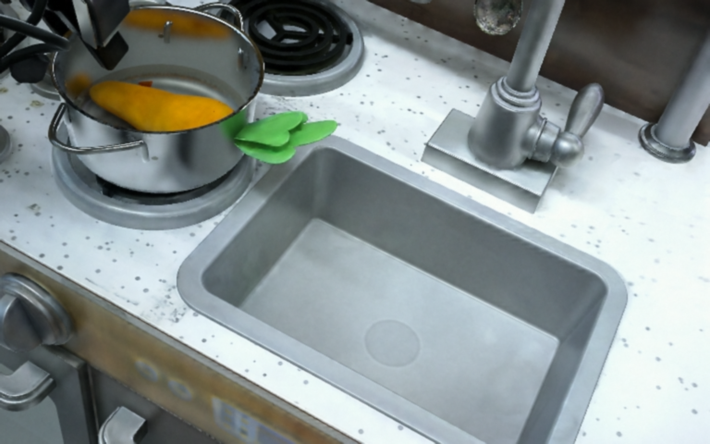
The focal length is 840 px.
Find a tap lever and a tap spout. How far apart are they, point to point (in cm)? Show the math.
Tap lever: at (580, 122), depth: about 58.6 cm
Tap spout: at (527, 44), depth: about 53.6 cm
Gap in the image plane: about 6.4 cm
Depth gap = 58.6 - 53.6 = 5.0 cm
Distance = sqrt(gap in the image plane^2 + depth gap^2) = sqrt(6.4^2 + 5.0^2) = 8.1 cm
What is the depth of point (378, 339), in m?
0.58
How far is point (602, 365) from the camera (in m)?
0.51
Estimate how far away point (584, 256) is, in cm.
56.9
